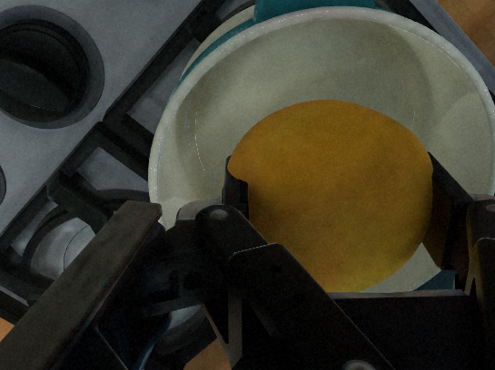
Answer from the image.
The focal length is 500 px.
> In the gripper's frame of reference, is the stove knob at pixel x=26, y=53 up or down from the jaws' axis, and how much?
Go 2.6 cm up.
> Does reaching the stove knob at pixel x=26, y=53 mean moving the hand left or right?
Left, no doubt.
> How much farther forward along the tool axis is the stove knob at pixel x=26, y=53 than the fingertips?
Approx. 7.1 cm.
